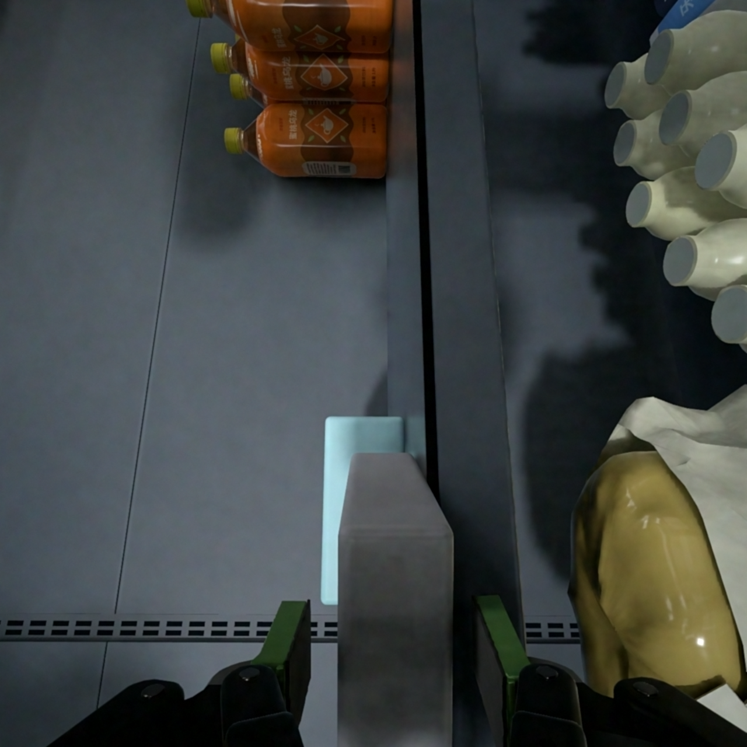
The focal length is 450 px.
When point (316, 415) and point (477, 93) are compared by distance to the fingertips, the closer is point (477, 93).
Measured against the claw, point (698, 257) lies right.
The axial distance from the jaws to point (698, 257) is 18.9 centimeters.
Viewed through the wrist-mounted camera, point (698, 257) is displaced vertically from the gripper's boresight by 19.8 centimeters up.
